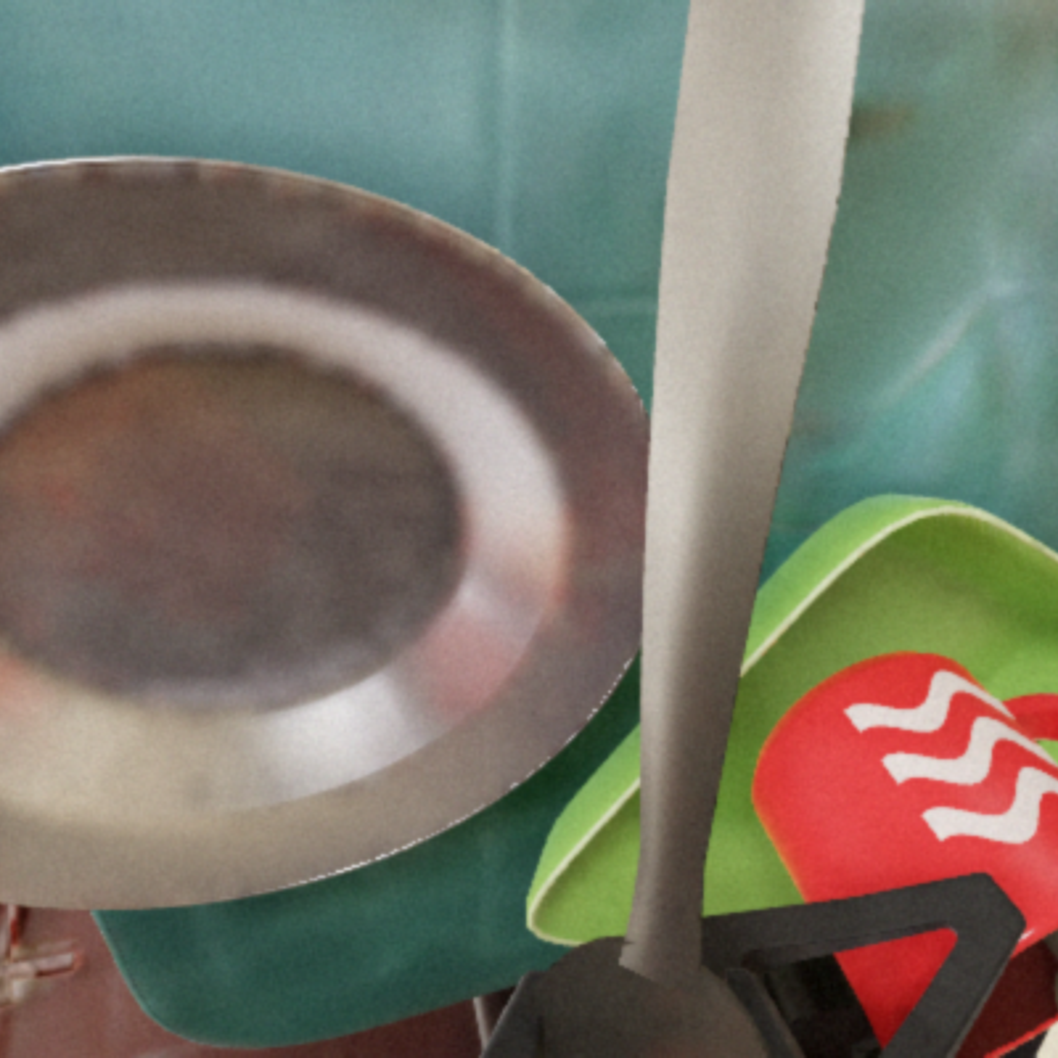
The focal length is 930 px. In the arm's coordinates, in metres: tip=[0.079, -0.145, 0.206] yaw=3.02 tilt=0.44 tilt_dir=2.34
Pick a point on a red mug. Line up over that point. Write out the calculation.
Red mug: at (919, 755)
Where the gripper would land: (432, 416)
Error right in the image ~ 0.104 m
Error up in the image ~ -0.082 m
Image right, in the arm's axes = (cos(yaw), sin(yaw)) = (cos(3.02), sin(3.02)) = (-0.993, 0.121)
Image up, in the arm's axes = (-sin(yaw), cos(yaw)) = (-0.121, -0.993)
Move = error right * image right + error up * image up = 0.104 * (-0.993, 0.121) + (-0.082) * (-0.121, -0.993) = (-0.093, 0.094) m
Goal = tip + move = (0.079, -0.145) + (-0.093, 0.094) = (-0.014, -0.051) m
Distance to move = sqrt((-0.093)**2 + 0.094**2) = 0.132 m
Lined up before moving (within 0.02 m)? 0.132 >= 0.02, so no
